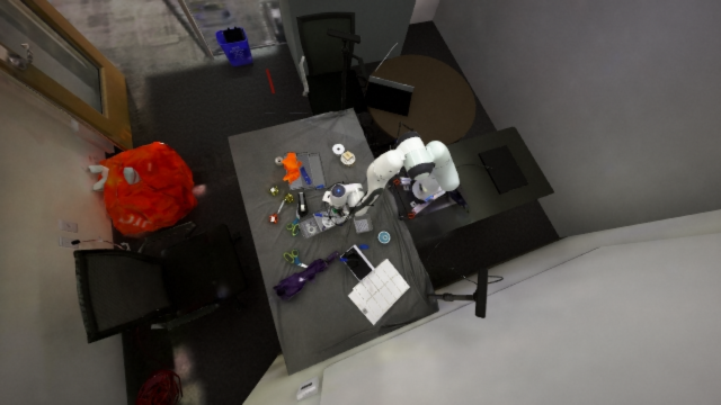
Q: Looking at this photo, what's the depth of the orange bag at x=160, y=172? No need to be exact.
A: About 1.9 m.
Q: Which sits in front relative to the camera, the laptop at x=398, y=96 or the white label sheets at x=380, y=279?
A: The white label sheets.
Q: I want to know how far pixel x=379, y=360 is from the camera. No need to be exact.
A: About 1.1 m.
Q: Would you say the chair at x=132, y=282 sits under 2 m away from the camera? (Y/N)
A: Y.
